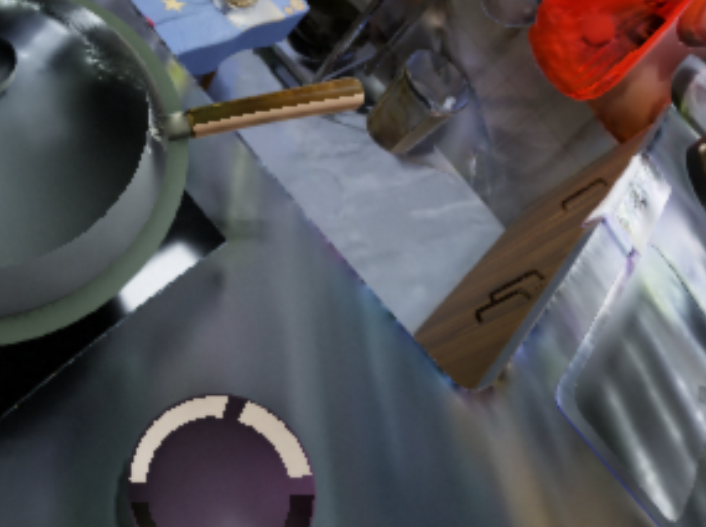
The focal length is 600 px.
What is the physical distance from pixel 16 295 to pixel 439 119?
1603mm

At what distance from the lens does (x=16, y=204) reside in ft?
1.20

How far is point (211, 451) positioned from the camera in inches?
21.85

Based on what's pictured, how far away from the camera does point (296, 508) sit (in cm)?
55.1

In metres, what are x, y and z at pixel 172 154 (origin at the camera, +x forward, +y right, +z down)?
(0.502, -0.160, -0.094)

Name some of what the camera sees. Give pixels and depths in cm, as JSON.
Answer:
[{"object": "wok", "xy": [132, 261], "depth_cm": 44.9}, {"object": "cylindrical container", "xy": [417, 115], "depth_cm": 180.3}, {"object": "shallow dish", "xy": [201, 456], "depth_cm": 54.8}]

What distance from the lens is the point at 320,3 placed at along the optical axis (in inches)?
68.99

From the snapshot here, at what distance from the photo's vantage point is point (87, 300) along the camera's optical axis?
0.42 m

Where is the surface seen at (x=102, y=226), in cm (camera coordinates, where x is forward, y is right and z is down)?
(41.7, -18.7, -2.7)

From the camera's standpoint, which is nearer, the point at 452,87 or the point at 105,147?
the point at 105,147

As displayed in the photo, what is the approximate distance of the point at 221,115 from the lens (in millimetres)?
512

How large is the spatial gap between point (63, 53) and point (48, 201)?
0.409 ft

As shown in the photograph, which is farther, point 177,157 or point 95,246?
point 177,157

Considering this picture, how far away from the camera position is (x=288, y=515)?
54.9 cm

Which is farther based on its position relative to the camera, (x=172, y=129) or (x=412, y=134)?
(x=412, y=134)

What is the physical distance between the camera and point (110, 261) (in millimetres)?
433

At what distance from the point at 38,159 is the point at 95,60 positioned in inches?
4.15

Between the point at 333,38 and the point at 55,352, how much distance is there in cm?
146.9
